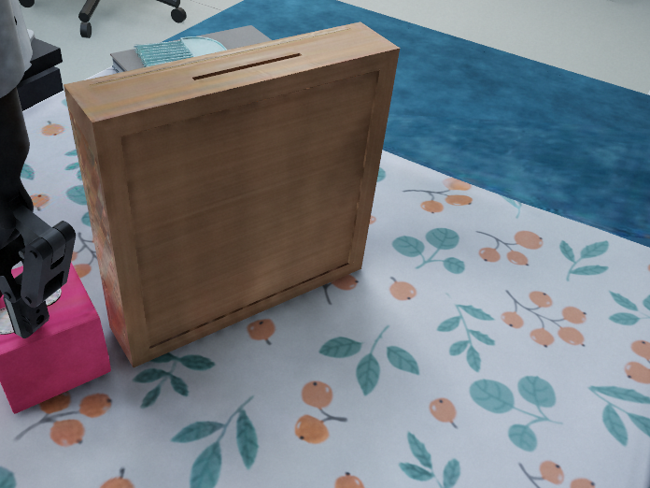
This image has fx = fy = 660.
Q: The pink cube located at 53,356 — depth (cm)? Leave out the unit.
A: 45.2
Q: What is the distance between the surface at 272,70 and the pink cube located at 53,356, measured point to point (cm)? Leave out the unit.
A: 24.3
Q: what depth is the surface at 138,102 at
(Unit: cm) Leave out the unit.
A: 38.2
